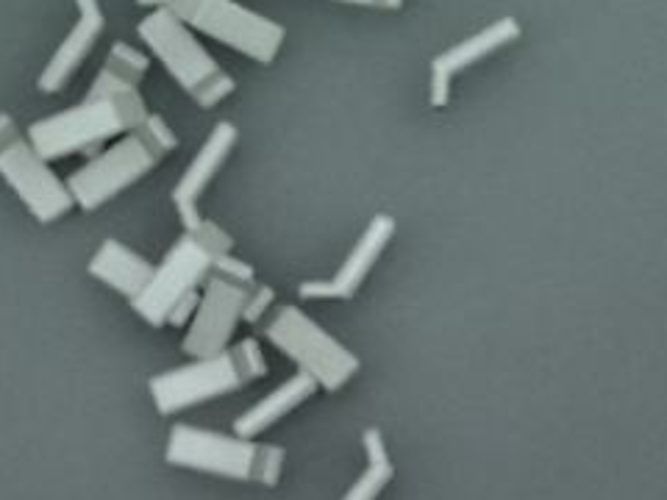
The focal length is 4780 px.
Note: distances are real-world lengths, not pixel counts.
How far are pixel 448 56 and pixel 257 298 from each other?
0.03 m

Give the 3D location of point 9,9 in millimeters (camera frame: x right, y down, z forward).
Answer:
(-34, -25, 501)

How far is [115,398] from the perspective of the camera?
0.49 m

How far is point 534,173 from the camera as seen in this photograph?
49.8 cm

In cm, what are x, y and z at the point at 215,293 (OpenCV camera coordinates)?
(-1.2, 0.4, 49.2)

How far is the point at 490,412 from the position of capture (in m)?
0.49

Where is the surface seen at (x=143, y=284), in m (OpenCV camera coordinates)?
(-0.020, 0.004, 0.494)

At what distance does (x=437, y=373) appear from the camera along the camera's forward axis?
0.49 meters

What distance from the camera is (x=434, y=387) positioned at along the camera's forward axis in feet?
1.62

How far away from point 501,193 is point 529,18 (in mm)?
19

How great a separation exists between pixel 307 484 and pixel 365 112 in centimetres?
3.9

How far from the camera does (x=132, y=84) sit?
19.55 inches

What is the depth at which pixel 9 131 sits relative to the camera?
1.623ft

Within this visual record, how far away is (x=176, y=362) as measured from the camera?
1.626 feet

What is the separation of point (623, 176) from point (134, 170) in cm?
5.1

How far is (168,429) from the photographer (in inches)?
19.47

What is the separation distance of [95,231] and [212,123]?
1.7 centimetres
